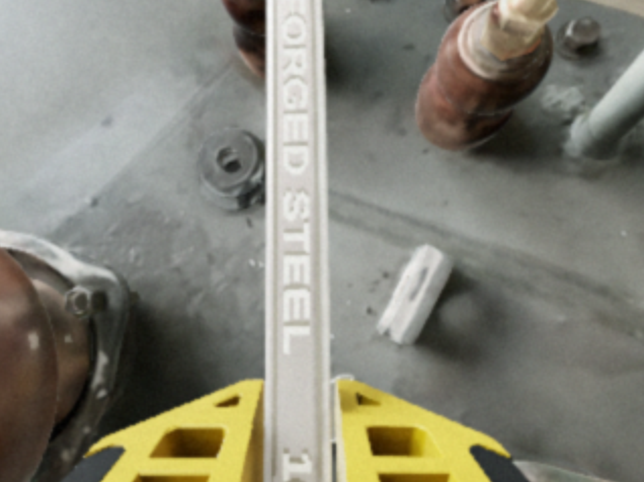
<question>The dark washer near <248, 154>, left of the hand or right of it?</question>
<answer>With respect to the fingers, the dark washer near <248, 154> is located on the left.</answer>
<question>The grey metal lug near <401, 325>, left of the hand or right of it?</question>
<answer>With respect to the fingers, the grey metal lug near <401, 325> is located on the right.</answer>
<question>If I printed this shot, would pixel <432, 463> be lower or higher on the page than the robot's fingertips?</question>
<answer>Pixel <432, 463> is lower in the shot.</answer>
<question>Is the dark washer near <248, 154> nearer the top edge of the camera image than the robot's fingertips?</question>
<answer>Yes.</answer>
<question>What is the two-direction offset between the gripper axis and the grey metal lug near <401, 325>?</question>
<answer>The alignment correction needed for the grey metal lug near <401, 325> in the gripper's own frame is 0.048 m to the right and 0.046 m down.</answer>
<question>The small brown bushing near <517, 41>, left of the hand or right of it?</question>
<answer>With respect to the fingers, the small brown bushing near <517, 41> is located on the right.</answer>
